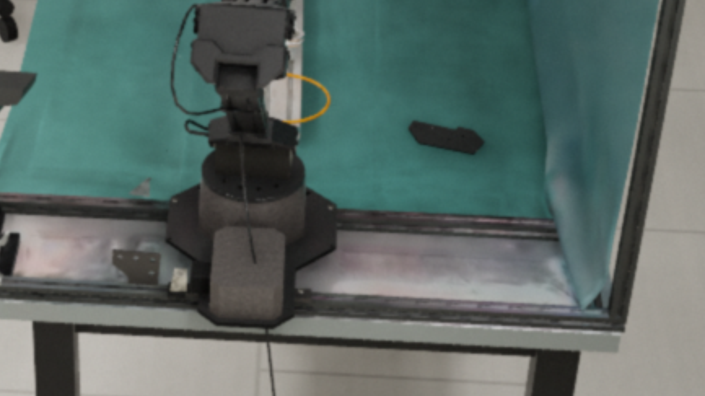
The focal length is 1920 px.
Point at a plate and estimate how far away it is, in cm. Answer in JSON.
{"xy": [448, 136], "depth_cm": 252.0}
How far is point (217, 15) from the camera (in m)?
1.965
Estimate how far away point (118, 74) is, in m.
2.664
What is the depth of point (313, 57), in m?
2.692
